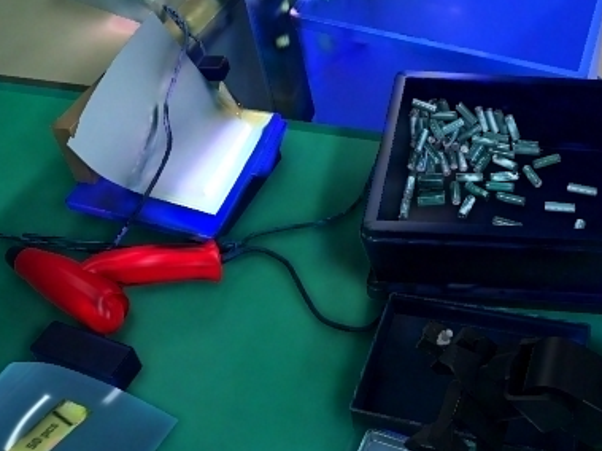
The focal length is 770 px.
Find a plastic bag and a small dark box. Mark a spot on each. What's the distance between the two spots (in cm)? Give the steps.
Plastic bag: at (69, 443), depth ≈ 92.0 cm
Small dark box: at (77, 354), depth ≈ 101.9 cm
Offset across the image ≈ 8.8 cm
Depth offset = 101.9 − 92.0 = 9.9 cm
Total distance = √(offset across the image² + depth offset²) = √(8.8² + 9.9²) = 13.2 cm
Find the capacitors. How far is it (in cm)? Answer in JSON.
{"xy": [491, 143], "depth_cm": 121.4}
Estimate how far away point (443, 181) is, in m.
1.199
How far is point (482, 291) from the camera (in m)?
1.025
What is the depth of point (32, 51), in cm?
175.0
